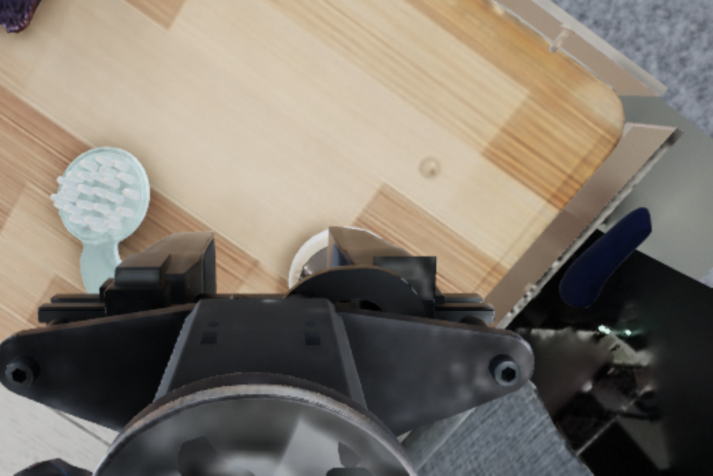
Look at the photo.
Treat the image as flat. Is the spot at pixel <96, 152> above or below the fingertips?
In the image, the spot at pixel <96, 152> is above the fingertips.
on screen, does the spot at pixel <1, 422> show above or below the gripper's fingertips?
The spot at pixel <1, 422> appears below the gripper's fingertips in the image.
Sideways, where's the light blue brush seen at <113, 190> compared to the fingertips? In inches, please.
About 2.6 in to the left.
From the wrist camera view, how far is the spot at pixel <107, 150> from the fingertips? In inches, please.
About 4.3 in from the spot at pixel <107, 150>.
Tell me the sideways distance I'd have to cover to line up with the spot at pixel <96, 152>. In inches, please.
Just about 3.0 in to the left.
